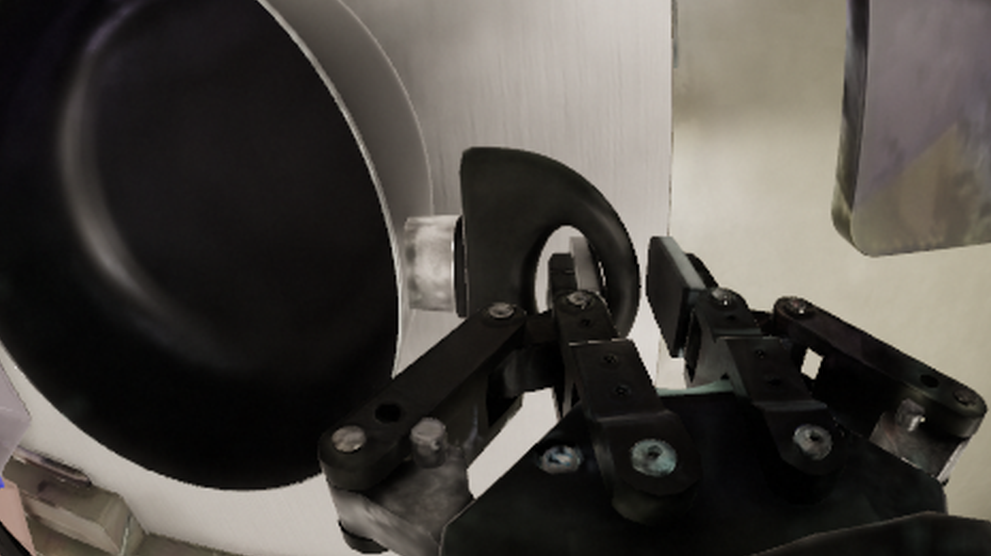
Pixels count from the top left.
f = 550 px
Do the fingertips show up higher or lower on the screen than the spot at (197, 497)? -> higher
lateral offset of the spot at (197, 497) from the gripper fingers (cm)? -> 30.2 left
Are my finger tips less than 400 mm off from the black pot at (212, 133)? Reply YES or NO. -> YES
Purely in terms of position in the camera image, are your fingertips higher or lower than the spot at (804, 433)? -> higher
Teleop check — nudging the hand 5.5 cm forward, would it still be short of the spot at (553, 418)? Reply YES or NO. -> YES
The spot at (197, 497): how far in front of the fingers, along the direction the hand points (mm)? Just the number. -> 101
